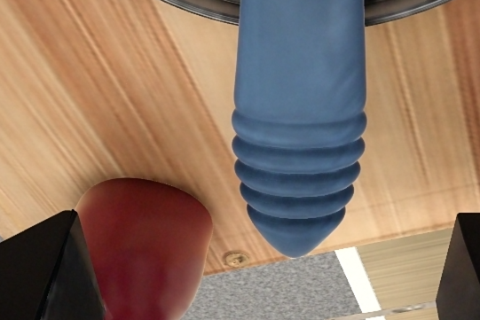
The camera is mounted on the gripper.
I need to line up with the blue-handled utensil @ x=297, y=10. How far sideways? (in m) 0.004 right
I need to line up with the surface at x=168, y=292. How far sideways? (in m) 0.026 left
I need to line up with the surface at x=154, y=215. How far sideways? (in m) 0.030 left
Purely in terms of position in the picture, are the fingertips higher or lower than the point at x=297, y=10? Lower.
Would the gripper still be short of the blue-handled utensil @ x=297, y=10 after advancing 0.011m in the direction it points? Yes.
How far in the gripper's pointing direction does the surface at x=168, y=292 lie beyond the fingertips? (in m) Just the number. 0.041
